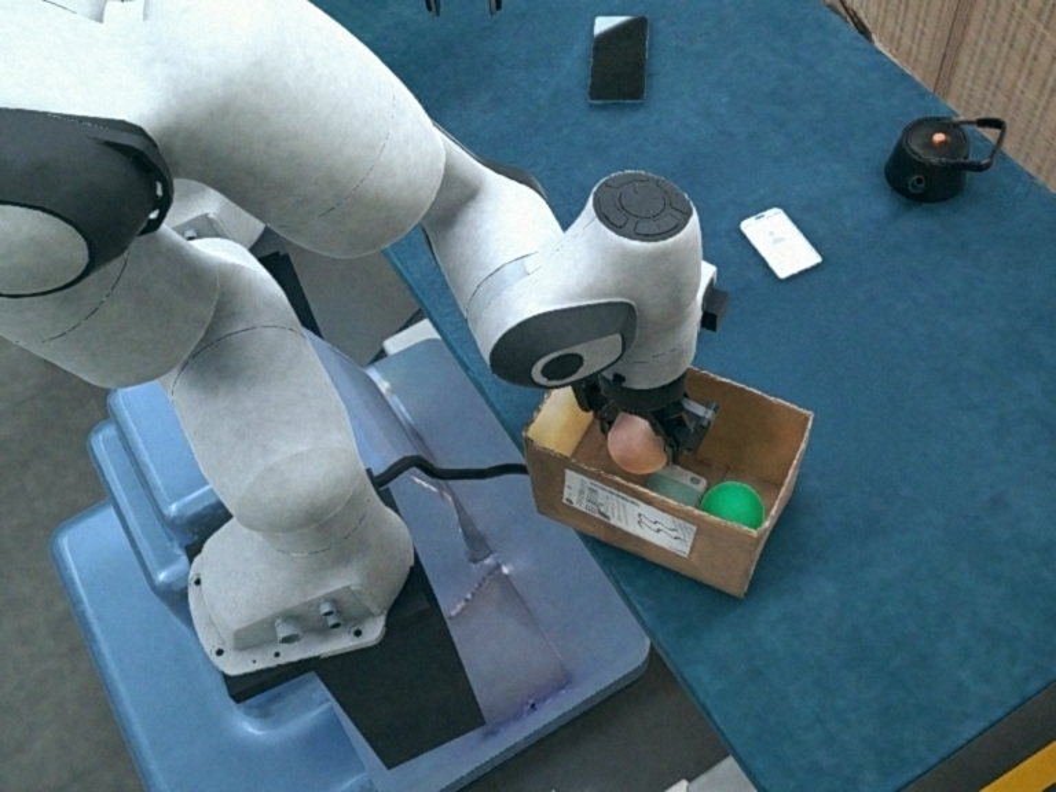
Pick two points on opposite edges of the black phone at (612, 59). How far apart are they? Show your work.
True span ≈ 7.3 cm
Edge pixels: (591, 59), (646, 61)
Apparent span = √((646 − 591)² + (61 − 59)²) = 55 px
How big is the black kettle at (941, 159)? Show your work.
True span ≈ 12.6 cm
Edge pixels: (887, 158), (993, 161)
Apparent span = √((993 − 887)² + (161 − 158)²) = 106 px
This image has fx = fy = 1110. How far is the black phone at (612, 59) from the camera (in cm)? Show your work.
Distance from the camera = focal length × true span / apparent span = 1110 × 7.3 / 55 = 147.3 cm
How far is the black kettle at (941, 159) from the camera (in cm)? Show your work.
Distance from the camera = focal length × true span / apparent span = 1110 × 12.6 / 106 = 131.9 cm
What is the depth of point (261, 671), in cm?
104.7
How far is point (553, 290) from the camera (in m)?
0.766
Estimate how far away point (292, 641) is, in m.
1.026
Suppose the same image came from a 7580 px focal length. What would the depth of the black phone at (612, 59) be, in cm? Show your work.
Distance from the camera = focal length × true span / apparent span = 7580 × 7.3 / 55 = 1006.1 cm
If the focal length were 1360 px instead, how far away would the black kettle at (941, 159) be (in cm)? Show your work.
Distance from the camera = focal length × true span / apparent span = 1360 × 12.6 / 106 = 161.7 cm
